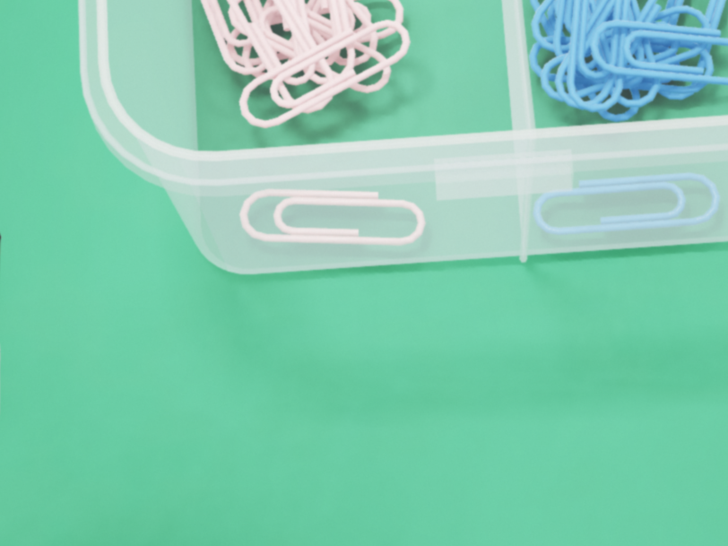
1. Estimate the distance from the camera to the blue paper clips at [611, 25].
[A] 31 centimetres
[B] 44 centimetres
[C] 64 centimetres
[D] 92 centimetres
[B]
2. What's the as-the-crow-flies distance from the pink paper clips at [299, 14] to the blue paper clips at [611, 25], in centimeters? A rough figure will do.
5 centimetres
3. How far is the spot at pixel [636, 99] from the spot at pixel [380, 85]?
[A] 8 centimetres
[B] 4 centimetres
[B]
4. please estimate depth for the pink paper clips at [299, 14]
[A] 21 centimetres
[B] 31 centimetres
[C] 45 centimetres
[C]
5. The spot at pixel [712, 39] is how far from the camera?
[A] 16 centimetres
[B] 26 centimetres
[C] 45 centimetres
[C]
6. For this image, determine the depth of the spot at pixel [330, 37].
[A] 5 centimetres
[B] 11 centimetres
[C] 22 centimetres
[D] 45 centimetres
[D]
